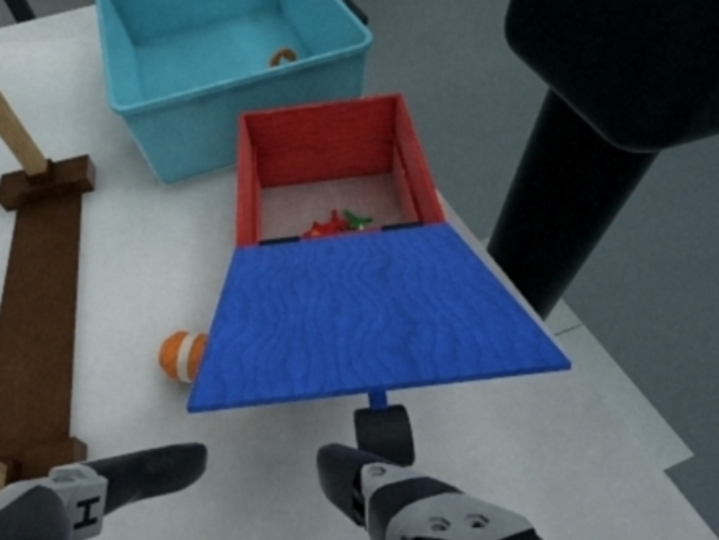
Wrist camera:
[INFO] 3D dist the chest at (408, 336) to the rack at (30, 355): 30.1 centimetres.
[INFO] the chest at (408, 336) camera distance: 18.9 centimetres.
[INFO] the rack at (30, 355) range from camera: 33.5 centimetres.
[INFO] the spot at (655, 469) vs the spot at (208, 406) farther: The spot at (655, 469).
